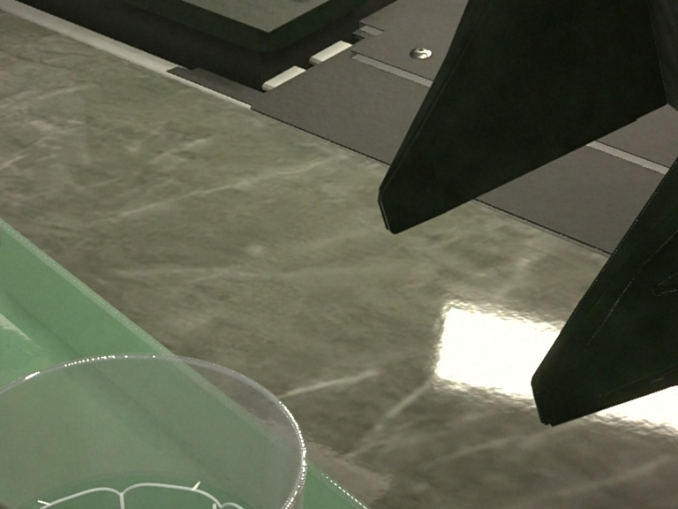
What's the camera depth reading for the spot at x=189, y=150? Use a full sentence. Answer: From the lens, the spot at x=189, y=150 is about 76.0 cm away.
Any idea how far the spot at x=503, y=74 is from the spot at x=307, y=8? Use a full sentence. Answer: The 3D distance between the spot at x=503, y=74 and the spot at x=307, y=8 comes to 33.1 cm.
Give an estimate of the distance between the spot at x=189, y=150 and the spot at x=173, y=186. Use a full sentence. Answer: The direct distance between the spot at x=189, y=150 and the spot at x=173, y=186 works out to 2.7 cm.
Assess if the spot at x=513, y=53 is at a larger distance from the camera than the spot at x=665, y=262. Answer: yes
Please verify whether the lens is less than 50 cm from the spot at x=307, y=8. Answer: no
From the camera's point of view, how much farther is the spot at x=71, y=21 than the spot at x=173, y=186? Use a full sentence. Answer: Relative to the spot at x=173, y=186, the spot at x=71, y=21 is further back by 12.8 cm.
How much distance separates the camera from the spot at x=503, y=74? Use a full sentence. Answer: The z-distance from the camera to the spot at x=503, y=74 is 47.6 cm.
